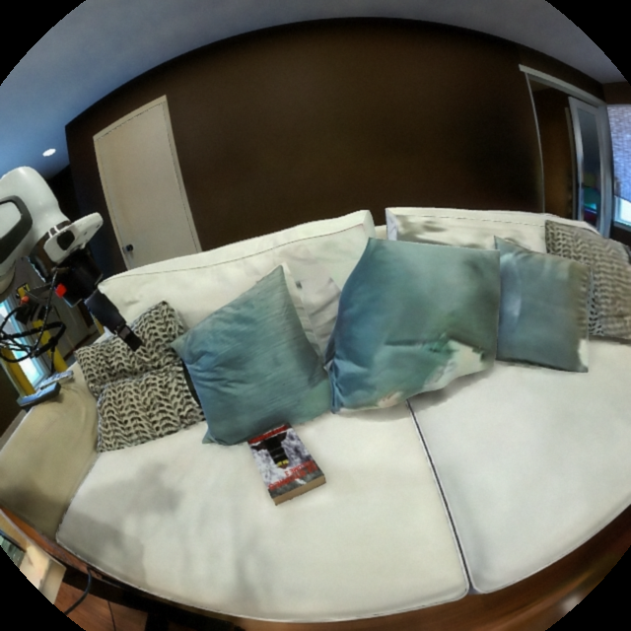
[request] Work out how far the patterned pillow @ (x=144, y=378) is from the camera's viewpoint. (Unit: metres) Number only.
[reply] 0.641
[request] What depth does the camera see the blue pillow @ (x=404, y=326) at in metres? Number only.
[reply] 0.527
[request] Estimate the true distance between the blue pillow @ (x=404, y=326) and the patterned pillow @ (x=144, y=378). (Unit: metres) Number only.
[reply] 0.692
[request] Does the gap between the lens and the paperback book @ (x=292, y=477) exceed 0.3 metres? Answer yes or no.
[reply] Yes.
